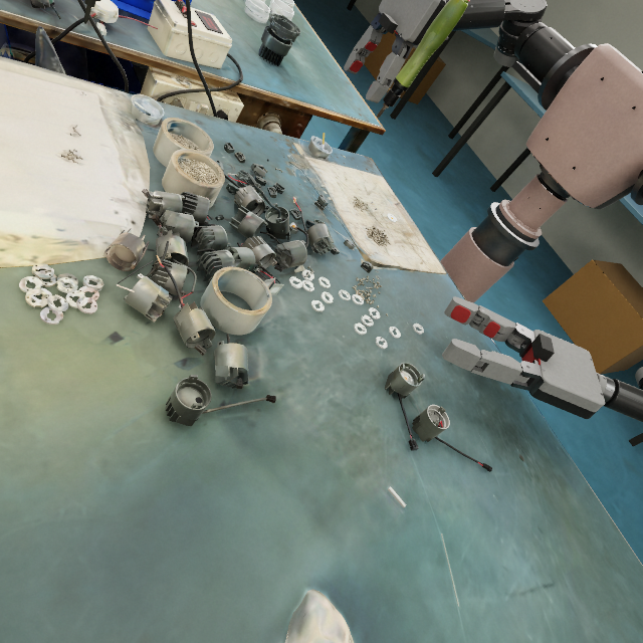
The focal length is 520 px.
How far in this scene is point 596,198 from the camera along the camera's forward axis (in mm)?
1190

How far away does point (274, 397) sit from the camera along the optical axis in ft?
2.31

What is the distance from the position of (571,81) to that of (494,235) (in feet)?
1.26

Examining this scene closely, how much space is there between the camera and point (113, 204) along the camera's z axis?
78.7 cm

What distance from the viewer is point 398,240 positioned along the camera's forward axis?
47.50 inches

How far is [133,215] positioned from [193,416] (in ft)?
1.18

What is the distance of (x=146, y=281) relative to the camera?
0.68 m

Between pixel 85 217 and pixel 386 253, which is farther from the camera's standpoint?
pixel 386 253

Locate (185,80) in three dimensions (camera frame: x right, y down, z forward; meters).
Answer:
(-0.325, -0.575, 1.249)

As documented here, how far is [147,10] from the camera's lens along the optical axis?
1.25 m

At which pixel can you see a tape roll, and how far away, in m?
[182, 180], 0.857 m

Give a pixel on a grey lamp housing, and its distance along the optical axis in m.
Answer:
(319, 237), 0.976 m

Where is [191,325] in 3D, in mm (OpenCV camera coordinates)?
(-170, 5, 684)

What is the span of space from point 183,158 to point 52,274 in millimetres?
346

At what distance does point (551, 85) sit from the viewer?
125.5 cm

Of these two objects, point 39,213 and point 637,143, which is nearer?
point 39,213

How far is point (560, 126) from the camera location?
1.20 metres

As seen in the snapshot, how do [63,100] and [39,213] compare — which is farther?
[63,100]

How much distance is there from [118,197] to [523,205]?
978 mm

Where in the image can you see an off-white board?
(356, 222)
